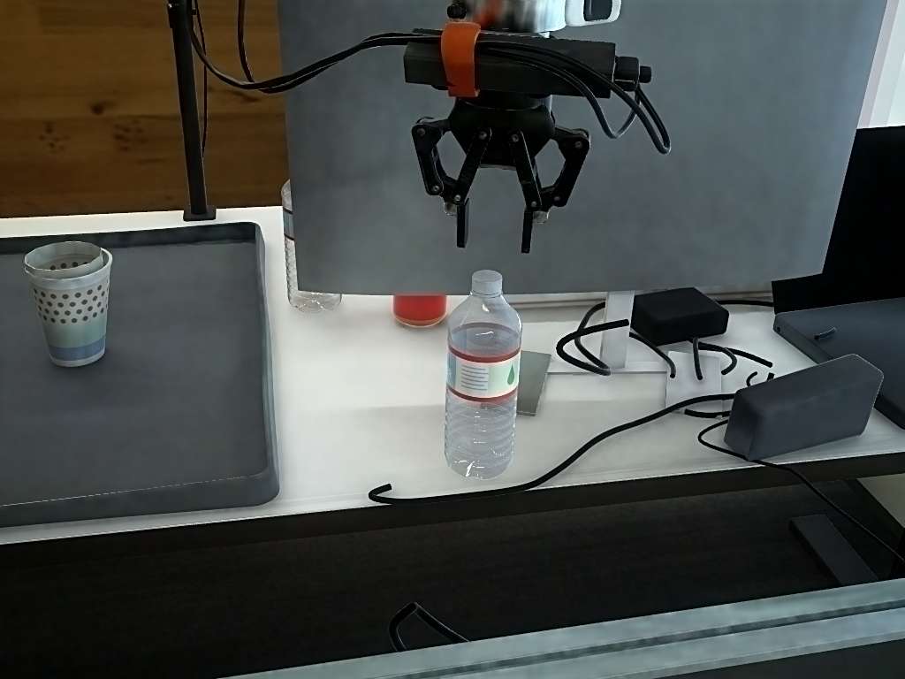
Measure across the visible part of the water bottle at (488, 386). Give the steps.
Actual size: about 6.4 cm
Opposite edges: (446, 386), (517, 387)
Apparent size = sqrt((517 - 446)^2 + (387 - 386)^2) = 71 px
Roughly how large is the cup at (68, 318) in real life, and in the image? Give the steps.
Actual size: about 13.7 cm
Opposite edges: (68, 241), (68, 366)
Apparent size = 366 - 241 = 125 px
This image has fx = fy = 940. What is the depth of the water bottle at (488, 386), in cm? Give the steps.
Depth = focal length * actual size / apparent size = 940 * 6.4 / 71 = 84.7 cm
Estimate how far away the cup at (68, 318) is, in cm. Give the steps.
Depth = focal length * actual size / apparent size = 940 * 13.7 / 125 = 103.0 cm
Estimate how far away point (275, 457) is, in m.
0.866
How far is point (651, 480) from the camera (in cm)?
89.0
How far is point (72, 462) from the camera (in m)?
0.877
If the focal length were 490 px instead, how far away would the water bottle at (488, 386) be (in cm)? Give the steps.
Depth = focal length * actual size / apparent size = 490 * 6.4 / 71 = 44.2 cm
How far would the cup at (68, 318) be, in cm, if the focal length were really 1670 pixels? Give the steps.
Depth = focal length * actual size / apparent size = 1670 * 13.7 / 125 = 183.0 cm
